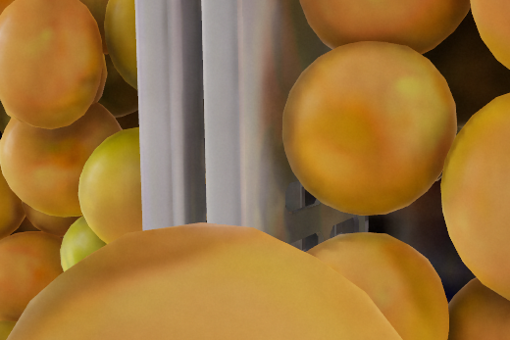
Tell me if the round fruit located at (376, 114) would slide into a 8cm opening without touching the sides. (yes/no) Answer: Yes
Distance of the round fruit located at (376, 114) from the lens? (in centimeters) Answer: Approximately 22.2cm
